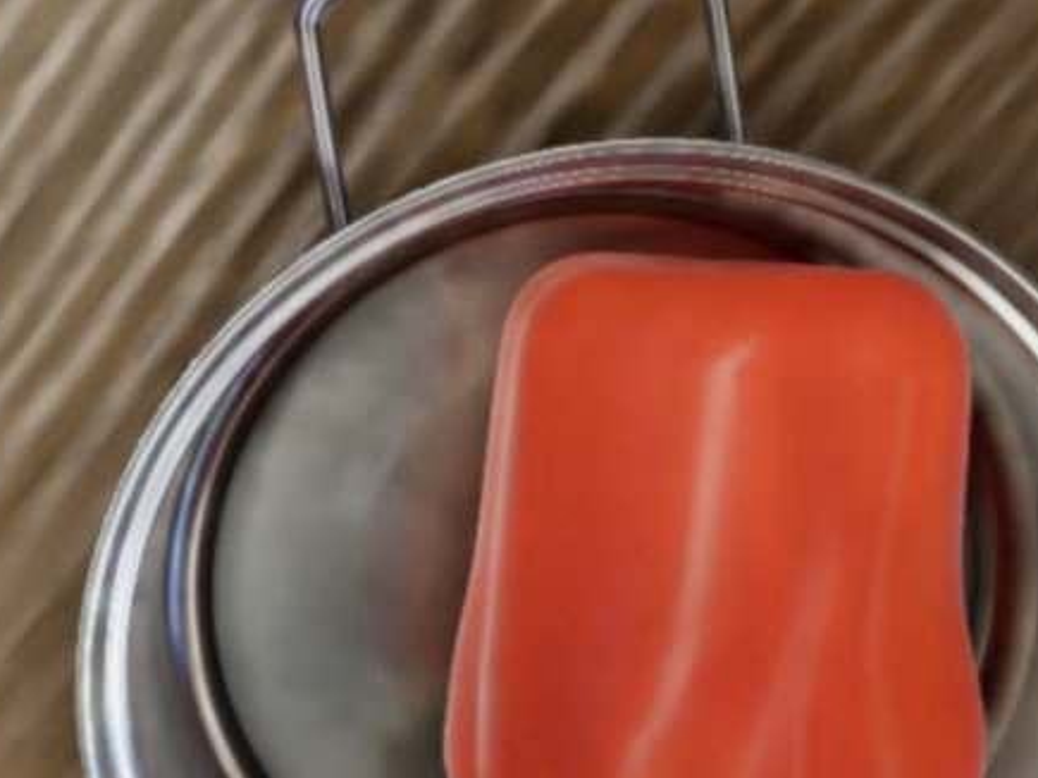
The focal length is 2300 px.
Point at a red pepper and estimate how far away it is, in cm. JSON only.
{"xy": [779, 726], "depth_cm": 19.3}
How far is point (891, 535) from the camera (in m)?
0.19
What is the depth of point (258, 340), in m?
0.20
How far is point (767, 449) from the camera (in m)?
0.19
